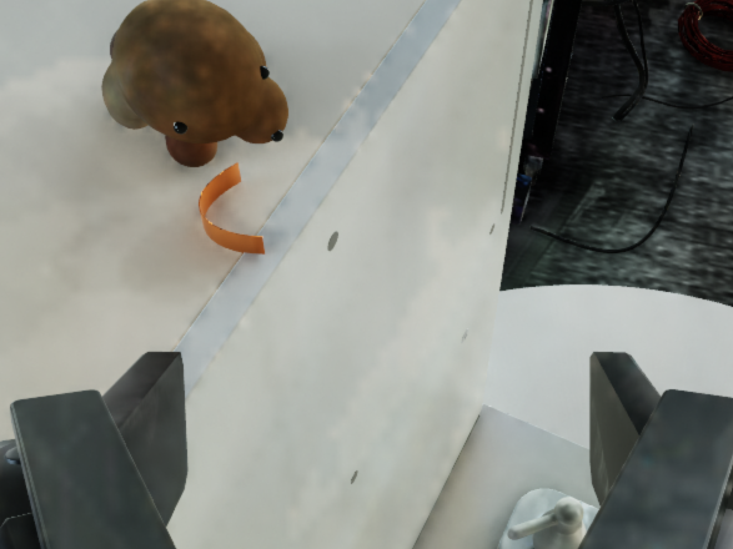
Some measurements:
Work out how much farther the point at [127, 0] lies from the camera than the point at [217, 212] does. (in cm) 4.3
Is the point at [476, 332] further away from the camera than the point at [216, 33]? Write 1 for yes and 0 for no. 1
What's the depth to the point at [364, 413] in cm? 35.7
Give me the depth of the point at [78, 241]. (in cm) 23.6
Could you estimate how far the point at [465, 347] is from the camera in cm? 49.4
